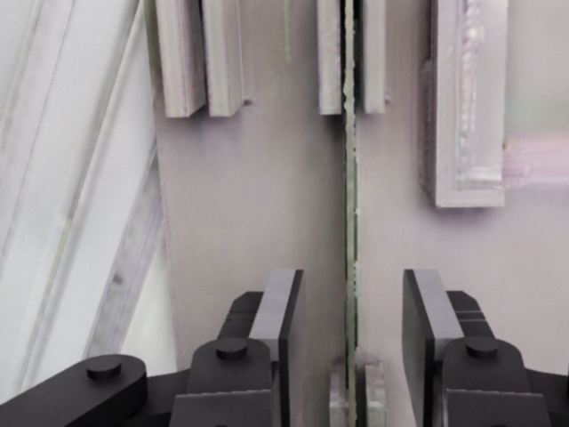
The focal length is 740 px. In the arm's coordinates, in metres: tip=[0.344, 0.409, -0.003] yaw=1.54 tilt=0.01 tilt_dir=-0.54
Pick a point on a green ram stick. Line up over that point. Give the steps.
Green ram stick: at (352, 417)
Where the gripper would land: (353, 282)
Gap right in the picture ≈ -0.001 m
Gap up in the picture ≈ -0.037 m
Picture right, in the arm's axes = (cos(yaw), sin(yaw)) = (cos(1.54), sin(1.54)) = (0.031, 1.000)
Picture up, in the arm's axes = (-sin(yaw), cos(yaw)) = (-1.000, 0.031)
Move = gap right * picture right + gap up * picture up = -0.001 * (0.031, 1.000) + (-0.037) * (-1.000, 0.031) = (0.037, -0.002) m
New position = tip + move = (0.344, 0.409) + (0.037, -0.002) = (0.381, 0.407) m
Distance to move = sqrt(0.037^2 + (-0.002)^2) = 0.037 m
Lined up to begin with (within 0.02 m)? 0.037 >= 0.02, so no
